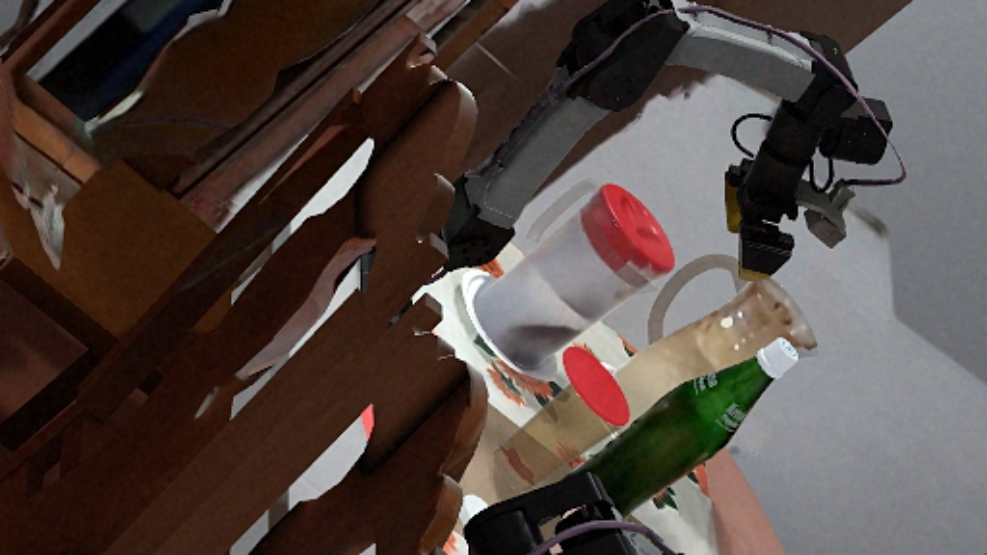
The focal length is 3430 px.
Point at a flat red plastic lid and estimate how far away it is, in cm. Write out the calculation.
Position in the image: (579, 365)
Endpoints: (562, 352), (628, 418)
Span in pixels = √((628 - 562)² + (418 - 352)²) = 93 px
True span ≈ 10.5 cm
Distance = focal length × true span / span in pixels = 3430 × 10.5 / 93 = 387.3 cm
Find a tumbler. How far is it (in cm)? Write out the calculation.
Position in the image: (573, 421)
Endpoints: (536, 412), (569, 462)
Span in pixels = √((569 - 536)² + (462 - 412)²) = 60 px
True span ≈ 6.5 cm
Distance = focal length × true span / span in pixels = 3430 × 6.5 / 60 = 371.6 cm
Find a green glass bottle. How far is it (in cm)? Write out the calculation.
Position in the image: (708, 407)
Endpoints: (653, 402), (703, 463)
Span in pixels = √((703 - 653)² + (463 - 402)²) = 79 px
True span ≈ 8.6 cm
Distance = focal length × true span / span in pixels = 3430 × 8.6 / 79 = 373.4 cm
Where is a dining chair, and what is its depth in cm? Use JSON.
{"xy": [419, 384], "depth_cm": 315.1}
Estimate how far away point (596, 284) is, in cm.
389.4
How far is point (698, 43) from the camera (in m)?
3.635
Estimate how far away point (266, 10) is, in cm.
425.9
